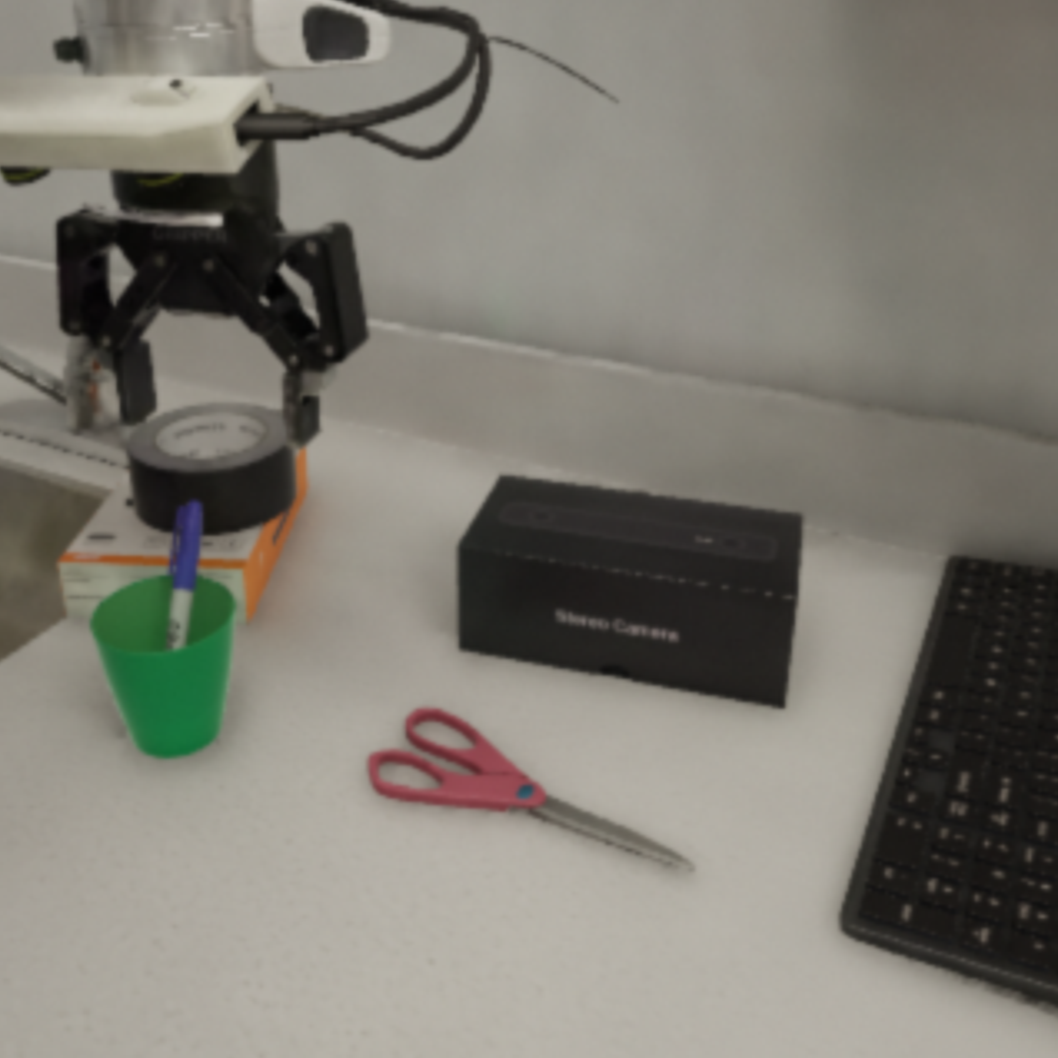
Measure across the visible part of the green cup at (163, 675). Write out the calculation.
Real size ~ 10.1 cm
Edge pixels: (163, 575), (163, 758)
Size in the image = 758 - 575 = 183 px
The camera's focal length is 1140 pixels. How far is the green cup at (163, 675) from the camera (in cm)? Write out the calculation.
Depth = focal length * real size / size in the image = 1140 * 10.1 / 183 = 62.9 cm
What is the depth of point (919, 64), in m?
0.737
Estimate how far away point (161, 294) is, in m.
0.529
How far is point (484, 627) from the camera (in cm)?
70.9
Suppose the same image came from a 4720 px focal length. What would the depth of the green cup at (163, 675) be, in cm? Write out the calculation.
Depth = focal length * real size / size in the image = 4720 * 10.1 / 183 = 260.5 cm
